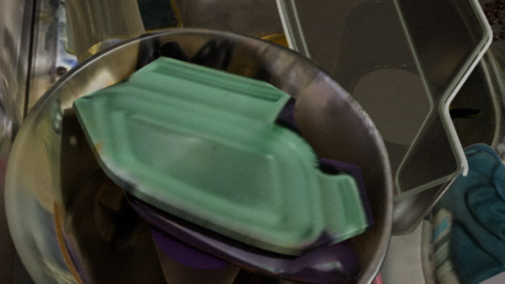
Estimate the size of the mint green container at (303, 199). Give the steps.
Physical size ≈ 19.6 cm
Opposite edges: (86, 94), (370, 208)
Size in the image = √((370 - 86)² + (208 - 94)²) = 306 px
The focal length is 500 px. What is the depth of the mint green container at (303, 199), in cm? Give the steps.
Depth = focal length · physical size / size in the image = 500 · 19.6 / 306 = 32.0 cm
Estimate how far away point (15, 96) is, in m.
0.42
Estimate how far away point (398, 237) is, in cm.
40.0
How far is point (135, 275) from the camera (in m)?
0.36
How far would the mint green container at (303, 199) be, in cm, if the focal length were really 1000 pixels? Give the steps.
Depth = focal length · physical size / size in the image = 1000 · 19.6 / 306 = 64.1 cm
